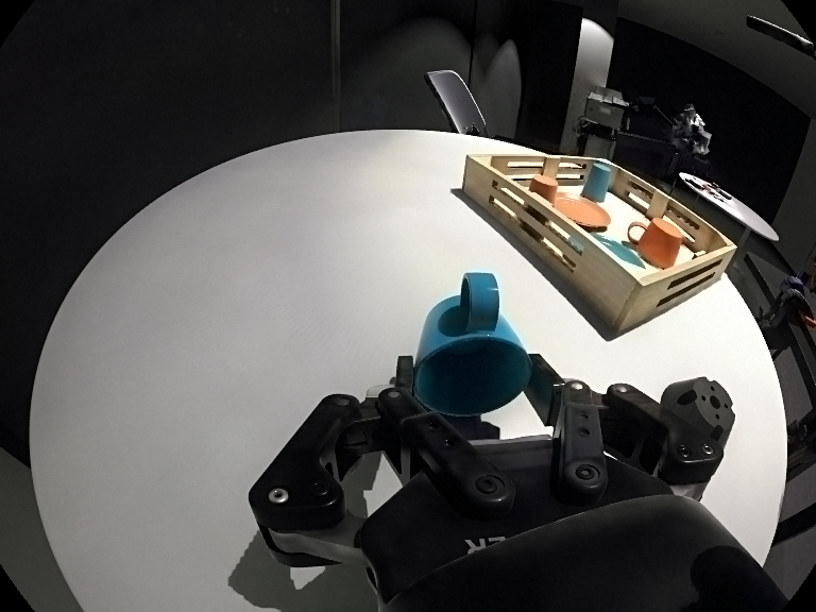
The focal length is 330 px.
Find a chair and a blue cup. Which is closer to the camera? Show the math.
Chair: pixel (468, 118), depth ≈ 94.4 cm
Blue cup: pixel (485, 366), depth ≈ 18.8 cm
Comparison: 18.8 < 94.4
Closer: blue cup
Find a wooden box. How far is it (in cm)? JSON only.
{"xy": [483, 173], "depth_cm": 37.1}
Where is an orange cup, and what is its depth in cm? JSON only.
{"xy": [665, 245], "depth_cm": 30.4}
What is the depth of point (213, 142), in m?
0.741
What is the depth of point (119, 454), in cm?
14.2
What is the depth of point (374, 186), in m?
0.427
